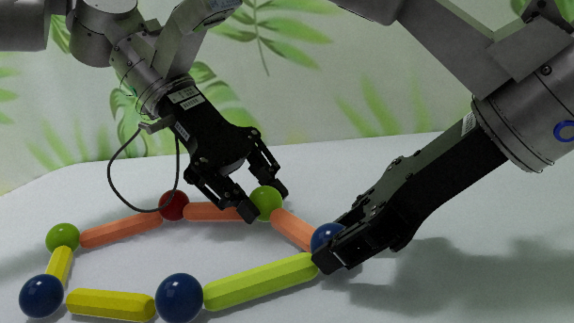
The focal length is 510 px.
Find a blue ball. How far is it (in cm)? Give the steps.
Pixel: (177, 303)
Endpoints: (154, 298), (203, 298)
Size in pixels = 203 - 154 = 49 px
Real size ≈ 3.3 cm
Distance = focal length × real size / size in pixels = 510 × 3.3 / 49 = 34.3 cm
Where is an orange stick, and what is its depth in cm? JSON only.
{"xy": [111, 228], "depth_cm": 52.5}
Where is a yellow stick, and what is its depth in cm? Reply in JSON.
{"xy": [95, 298], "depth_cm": 38.5}
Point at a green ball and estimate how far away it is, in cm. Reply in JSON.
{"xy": [68, 234], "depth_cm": 51.2}
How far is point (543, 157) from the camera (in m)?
0.28
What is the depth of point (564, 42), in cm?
26.7
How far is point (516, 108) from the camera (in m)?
0.28
